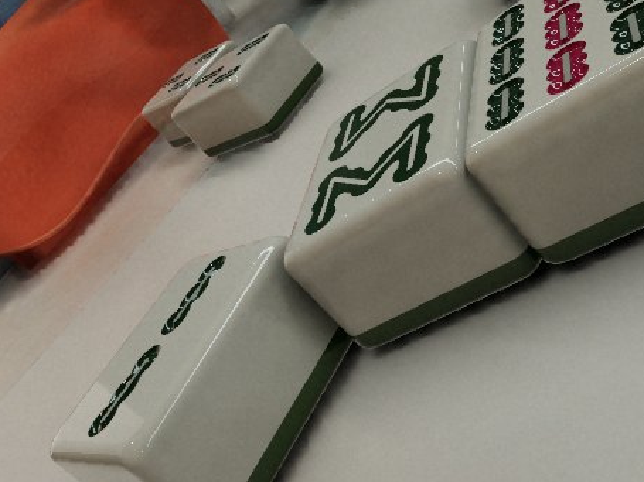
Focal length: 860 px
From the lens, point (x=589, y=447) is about 10 cm away.
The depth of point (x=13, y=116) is 44 cm.
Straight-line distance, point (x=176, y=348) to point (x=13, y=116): 34 cm.
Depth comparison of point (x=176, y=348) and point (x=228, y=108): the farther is point (x=228, y=108).
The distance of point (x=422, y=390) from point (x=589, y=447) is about 3 cm.
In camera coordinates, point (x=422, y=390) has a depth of 12 cm.
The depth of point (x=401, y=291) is 13 cm.
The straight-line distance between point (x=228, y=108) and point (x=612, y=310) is 18 cm.
